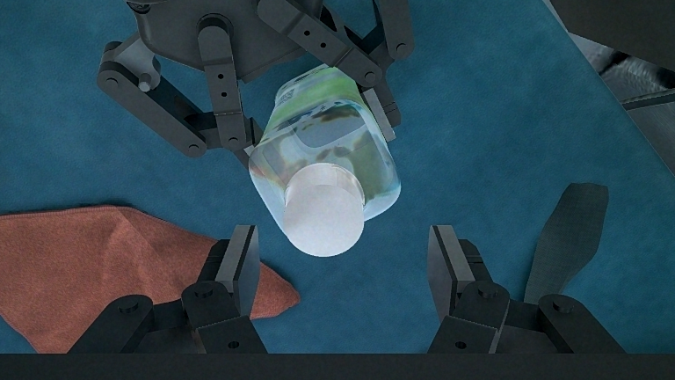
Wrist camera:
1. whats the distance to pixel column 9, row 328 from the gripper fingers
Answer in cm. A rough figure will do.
about 36 centimetres
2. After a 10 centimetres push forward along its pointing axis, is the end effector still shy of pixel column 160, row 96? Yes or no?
no
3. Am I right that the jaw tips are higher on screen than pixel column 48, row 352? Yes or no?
yes
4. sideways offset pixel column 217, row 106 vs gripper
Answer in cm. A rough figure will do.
left by 5 centimetres
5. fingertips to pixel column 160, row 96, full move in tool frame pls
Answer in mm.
left by 81 millimetres, up by 36 millimetres, forward by 74 millimetres
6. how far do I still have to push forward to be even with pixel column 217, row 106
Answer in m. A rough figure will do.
about 0.07 metres
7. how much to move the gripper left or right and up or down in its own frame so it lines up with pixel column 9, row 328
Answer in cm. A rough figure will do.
left by 26 centimetres, down by 17 centimetres
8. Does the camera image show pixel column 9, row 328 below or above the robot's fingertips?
below
